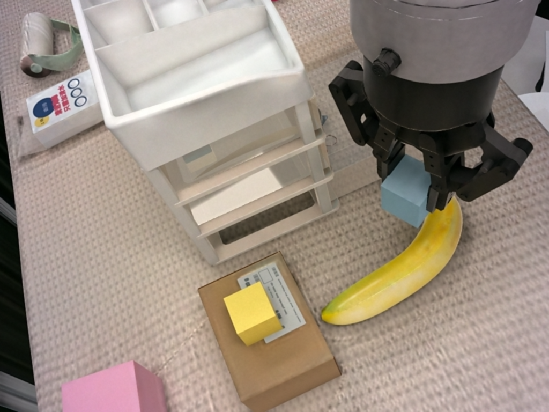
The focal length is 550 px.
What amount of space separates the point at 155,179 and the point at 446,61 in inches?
10.90

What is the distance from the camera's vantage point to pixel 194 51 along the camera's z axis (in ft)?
1.578

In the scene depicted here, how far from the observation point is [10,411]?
3.373 ft

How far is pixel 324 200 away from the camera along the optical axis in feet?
1.884

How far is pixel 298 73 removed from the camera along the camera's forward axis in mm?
419

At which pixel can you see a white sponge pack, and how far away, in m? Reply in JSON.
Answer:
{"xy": [50, 114], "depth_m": 0.727}

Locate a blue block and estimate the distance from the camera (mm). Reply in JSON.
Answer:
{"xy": [408, 196], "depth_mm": 401}

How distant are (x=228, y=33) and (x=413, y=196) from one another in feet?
0.710

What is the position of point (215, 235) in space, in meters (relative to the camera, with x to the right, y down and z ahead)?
(-0.066, 0.032, 0.610)

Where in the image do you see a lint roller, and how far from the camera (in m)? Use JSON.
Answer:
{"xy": [42, 56], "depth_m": 0.783}

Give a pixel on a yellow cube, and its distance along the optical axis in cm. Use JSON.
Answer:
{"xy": [247, 319], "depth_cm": 45.4}

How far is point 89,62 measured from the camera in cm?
43.6

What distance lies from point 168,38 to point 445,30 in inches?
11.44

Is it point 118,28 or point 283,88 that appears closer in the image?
point 283,88

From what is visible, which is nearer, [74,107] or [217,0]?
[217,0]

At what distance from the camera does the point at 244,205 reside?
0.547m

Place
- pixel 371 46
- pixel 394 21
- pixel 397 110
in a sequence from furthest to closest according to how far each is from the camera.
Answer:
pixel 397 110
pixel 371 46
pixel 394 21

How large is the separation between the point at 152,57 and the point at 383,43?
0.895 ft

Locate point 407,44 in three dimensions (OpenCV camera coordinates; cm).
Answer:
(5.9, -7.1, 24.2)

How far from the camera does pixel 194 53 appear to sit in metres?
0.483

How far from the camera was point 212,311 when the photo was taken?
50.2 centimetres

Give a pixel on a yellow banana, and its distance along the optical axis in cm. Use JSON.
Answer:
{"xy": [429, 255], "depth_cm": 51.4}
